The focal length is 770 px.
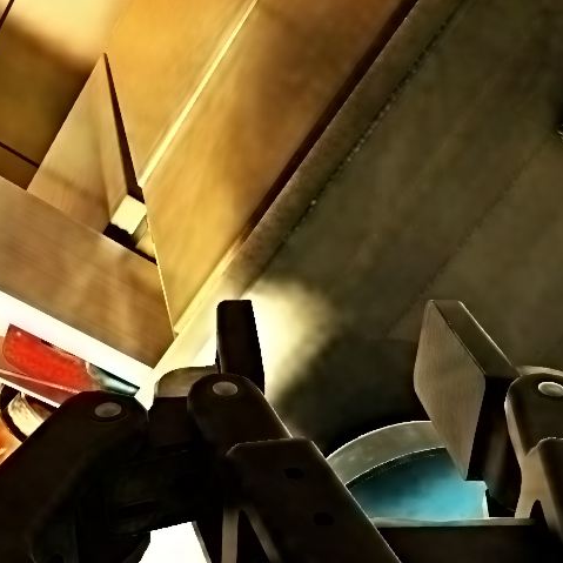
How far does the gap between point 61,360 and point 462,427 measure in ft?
1.15

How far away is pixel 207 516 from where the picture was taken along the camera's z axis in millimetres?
123

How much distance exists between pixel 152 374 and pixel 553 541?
250mm

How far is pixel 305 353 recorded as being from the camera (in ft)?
1.00

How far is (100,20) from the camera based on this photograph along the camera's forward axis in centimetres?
111.0

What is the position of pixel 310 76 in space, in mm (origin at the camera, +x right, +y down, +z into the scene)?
(11, -86, 352)

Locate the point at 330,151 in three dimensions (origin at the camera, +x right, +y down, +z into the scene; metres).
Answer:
(0.016, -0.045, 0.291)

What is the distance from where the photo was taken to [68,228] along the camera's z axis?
0.47m

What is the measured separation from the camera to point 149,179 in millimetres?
514

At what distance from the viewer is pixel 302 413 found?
1.043 ft

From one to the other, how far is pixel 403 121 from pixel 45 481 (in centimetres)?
20.9

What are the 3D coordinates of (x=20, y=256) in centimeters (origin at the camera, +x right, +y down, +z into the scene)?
(-13.3, -1.3, 38.5)

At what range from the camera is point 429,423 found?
0.31 m

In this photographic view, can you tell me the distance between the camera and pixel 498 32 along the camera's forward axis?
27.2 cm

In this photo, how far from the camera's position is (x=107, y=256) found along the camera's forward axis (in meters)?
0.47
